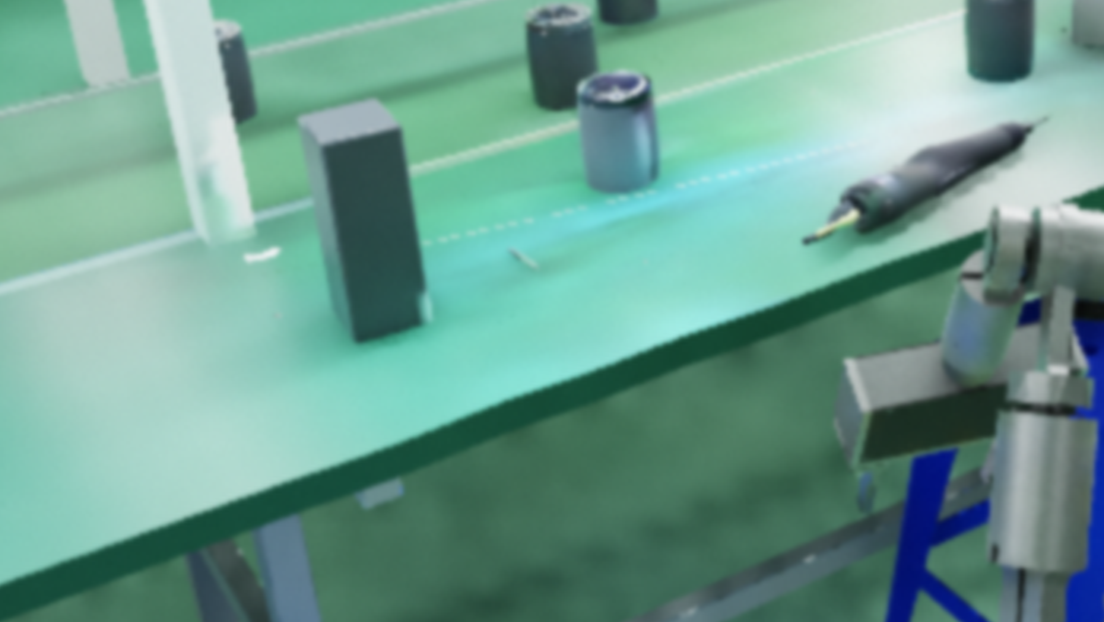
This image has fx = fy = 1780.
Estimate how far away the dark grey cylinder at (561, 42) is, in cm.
183.0
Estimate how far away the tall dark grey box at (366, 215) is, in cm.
136.3
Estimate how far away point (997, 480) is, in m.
1.059
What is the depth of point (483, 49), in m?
1.946
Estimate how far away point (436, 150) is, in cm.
170.6
